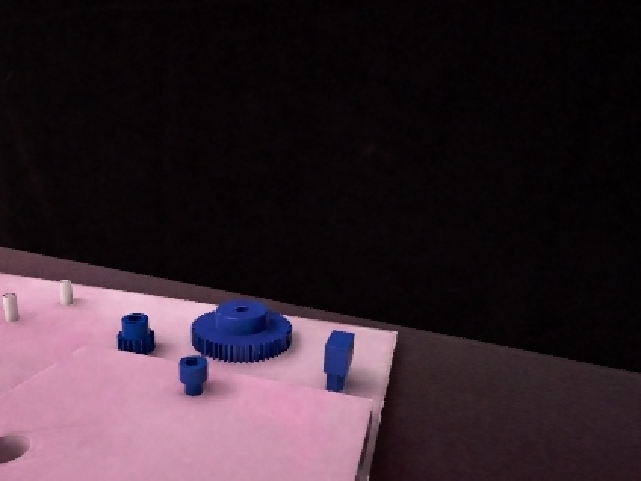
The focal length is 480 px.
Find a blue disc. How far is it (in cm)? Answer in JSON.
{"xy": [221, 339], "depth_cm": 26.9}
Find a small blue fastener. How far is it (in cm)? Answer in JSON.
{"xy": [189, 377], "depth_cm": 20.0}
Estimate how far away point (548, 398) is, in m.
0.25
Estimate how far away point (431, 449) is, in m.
0.20
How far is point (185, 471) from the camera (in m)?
0.16
